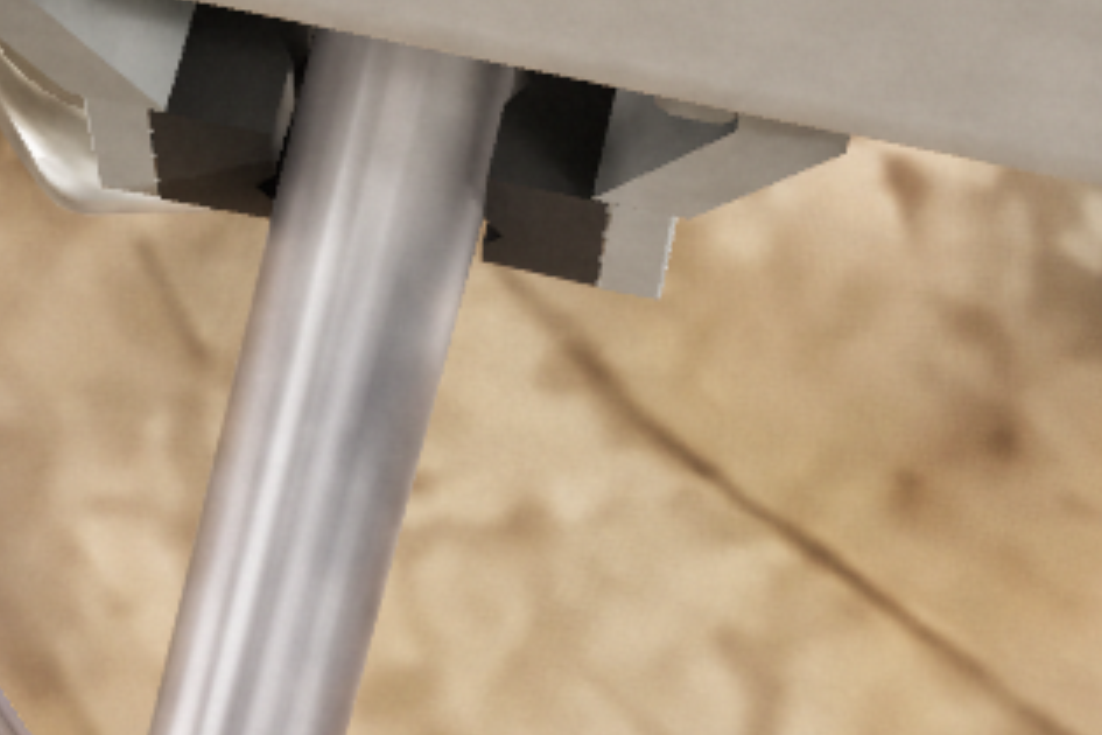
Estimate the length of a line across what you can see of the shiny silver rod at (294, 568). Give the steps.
Actual size ~ 1.4 cm
Edge pixels: (192, 544), (383, 590)
Apparent size = sqrt((383 - 192)**2 + (590 - 544)**2) = 196 px
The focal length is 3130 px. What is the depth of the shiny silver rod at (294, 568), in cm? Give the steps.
Depth = focal length * actual size / apparent size = 3130 * 1.4 / 196 = 22.4 cm
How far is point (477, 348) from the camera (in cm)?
40.8
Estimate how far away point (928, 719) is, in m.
0.389
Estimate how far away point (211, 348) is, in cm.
40.4
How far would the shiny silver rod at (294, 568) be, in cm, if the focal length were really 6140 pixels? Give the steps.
Depth = focal length * actual size / apparent size = 6140 * 1.4 / 196 = 43.9 cm
